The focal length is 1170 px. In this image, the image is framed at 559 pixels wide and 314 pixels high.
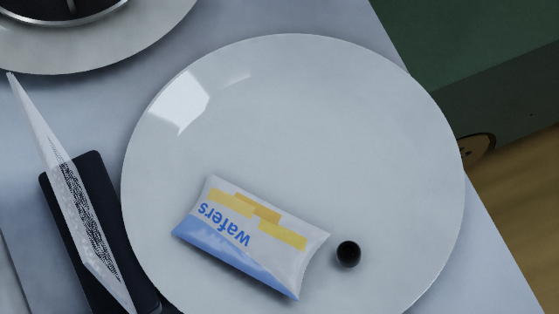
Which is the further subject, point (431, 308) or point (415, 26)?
point (415, 26)

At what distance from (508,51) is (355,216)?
482 mm

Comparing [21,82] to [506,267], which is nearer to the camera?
[506,267]

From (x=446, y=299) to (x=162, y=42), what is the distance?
335 mm

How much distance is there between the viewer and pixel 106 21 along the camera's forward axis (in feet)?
3.35

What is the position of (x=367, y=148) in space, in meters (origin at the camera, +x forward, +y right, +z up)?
(0.974, 0.073, 0.007)

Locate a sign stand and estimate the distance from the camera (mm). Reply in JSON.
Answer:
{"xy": [82, 211], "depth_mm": 841}

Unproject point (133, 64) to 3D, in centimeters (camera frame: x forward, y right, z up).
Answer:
(101.9, -12.8, 8.0)

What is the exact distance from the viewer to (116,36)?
3.306ft

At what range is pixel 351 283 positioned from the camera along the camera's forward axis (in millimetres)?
922

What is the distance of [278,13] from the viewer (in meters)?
1.04

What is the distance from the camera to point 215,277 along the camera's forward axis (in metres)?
0.93

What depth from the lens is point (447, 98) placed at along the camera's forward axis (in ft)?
4.49

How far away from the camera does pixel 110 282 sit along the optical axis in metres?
0.81

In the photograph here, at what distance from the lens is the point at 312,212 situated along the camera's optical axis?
95.1 centimetres

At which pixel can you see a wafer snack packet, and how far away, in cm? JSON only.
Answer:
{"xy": [286, 242], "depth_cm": 91.8}

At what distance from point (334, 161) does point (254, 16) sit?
16.2 centimetres

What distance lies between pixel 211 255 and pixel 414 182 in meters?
0.18

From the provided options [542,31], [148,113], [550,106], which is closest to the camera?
[148,113]
